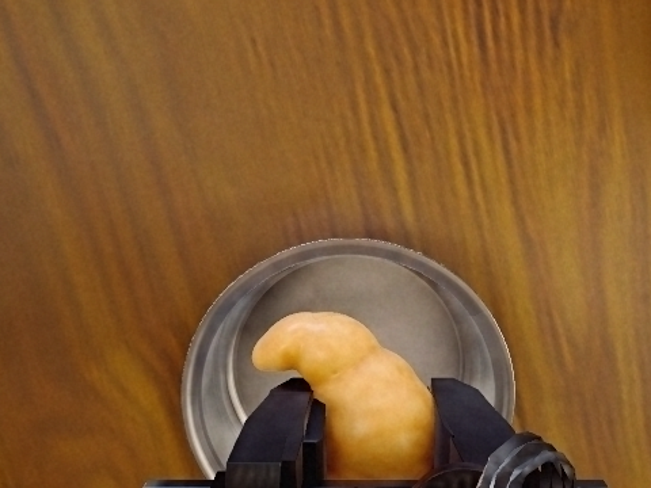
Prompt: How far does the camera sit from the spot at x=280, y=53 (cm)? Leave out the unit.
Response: 20.2

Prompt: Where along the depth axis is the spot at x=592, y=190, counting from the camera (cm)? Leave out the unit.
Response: 20.6

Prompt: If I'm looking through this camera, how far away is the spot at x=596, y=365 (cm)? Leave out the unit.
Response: 21.7

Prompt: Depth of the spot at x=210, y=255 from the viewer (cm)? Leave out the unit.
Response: 21.4

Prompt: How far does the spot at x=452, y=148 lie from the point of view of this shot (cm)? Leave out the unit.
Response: 20.5

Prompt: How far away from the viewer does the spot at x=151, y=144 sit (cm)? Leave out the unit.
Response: 20.9

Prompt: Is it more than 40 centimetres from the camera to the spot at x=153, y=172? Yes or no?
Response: no

